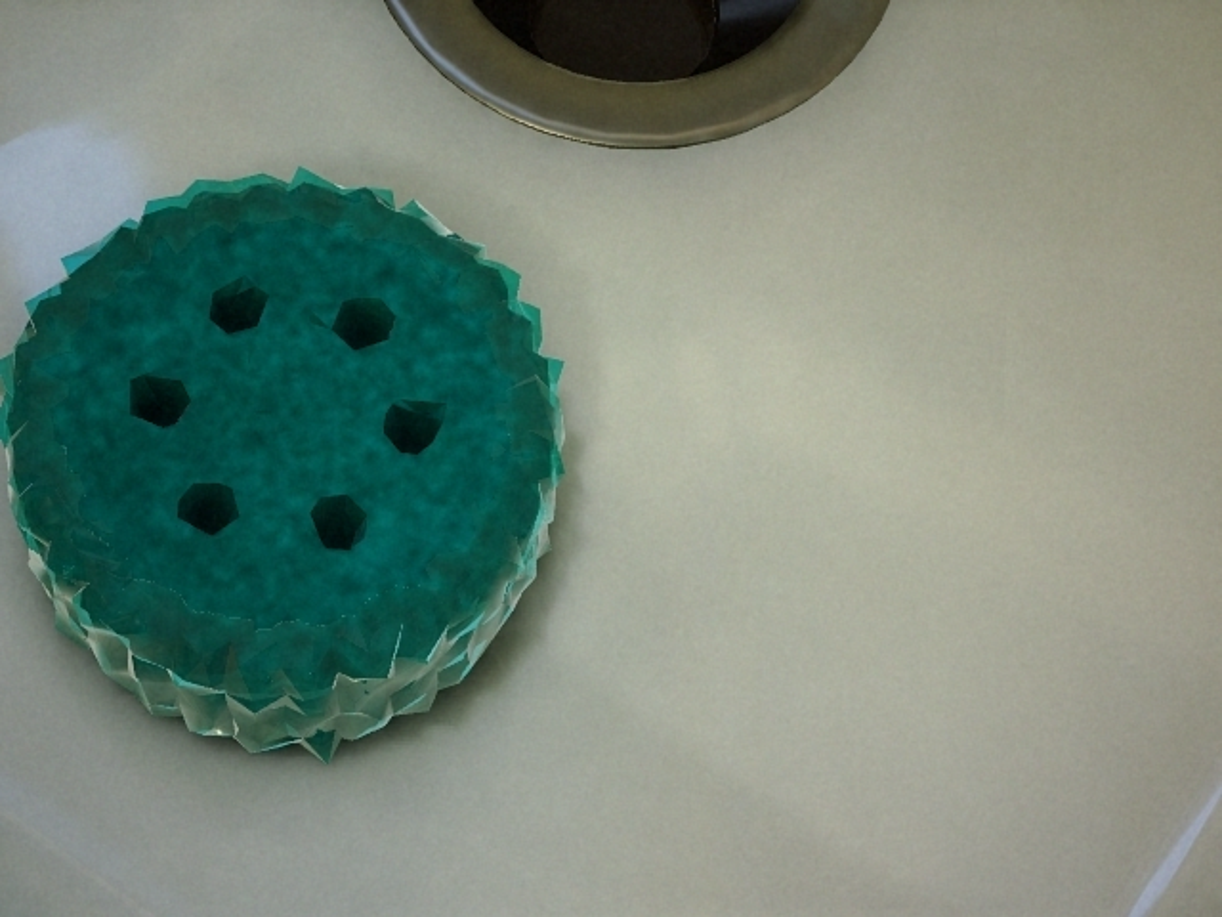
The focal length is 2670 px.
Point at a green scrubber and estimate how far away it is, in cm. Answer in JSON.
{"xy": [382, 425], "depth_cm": 47.5}
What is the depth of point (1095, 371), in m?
0.53
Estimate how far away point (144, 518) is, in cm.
46.6
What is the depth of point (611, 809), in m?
0.49
